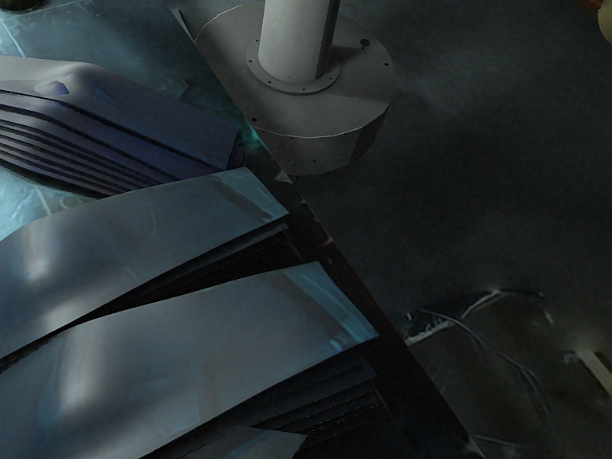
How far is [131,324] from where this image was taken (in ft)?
0.836

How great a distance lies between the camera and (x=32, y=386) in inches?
9.29

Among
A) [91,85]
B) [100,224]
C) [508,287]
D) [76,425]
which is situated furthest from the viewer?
[508,287]

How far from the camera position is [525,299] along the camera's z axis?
1281 mm

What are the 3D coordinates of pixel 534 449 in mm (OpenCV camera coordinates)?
(546, 529, 1064)

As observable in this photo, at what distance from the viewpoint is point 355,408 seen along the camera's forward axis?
0.948 ft

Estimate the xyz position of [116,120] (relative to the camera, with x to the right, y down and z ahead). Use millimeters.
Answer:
(-171, -98, 387)

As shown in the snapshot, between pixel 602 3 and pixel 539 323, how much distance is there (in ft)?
3.634

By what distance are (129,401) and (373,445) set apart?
0.190m

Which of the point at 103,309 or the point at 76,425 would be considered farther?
the point at 103,309

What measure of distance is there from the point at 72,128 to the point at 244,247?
19.1cm

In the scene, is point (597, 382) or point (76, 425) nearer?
point (76, 425)

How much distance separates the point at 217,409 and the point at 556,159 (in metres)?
1.716

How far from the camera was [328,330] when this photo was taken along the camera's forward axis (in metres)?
0.262

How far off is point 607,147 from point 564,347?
90.0 centimetres

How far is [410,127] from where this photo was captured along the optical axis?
1578mm

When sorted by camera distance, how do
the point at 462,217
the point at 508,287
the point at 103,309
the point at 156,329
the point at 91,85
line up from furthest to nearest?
the point at 462,217 → the point at 508,287 → the point at 91,85 → the point at 103,309 → the point at 156,329

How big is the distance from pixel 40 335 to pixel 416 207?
1.255 m

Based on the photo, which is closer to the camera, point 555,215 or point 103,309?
point 103,309

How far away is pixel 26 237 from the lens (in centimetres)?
27.7

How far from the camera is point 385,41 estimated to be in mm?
1824

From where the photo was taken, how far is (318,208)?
1.330 m

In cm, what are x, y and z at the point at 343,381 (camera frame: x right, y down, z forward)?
(2.3, 9.6, 27.6)
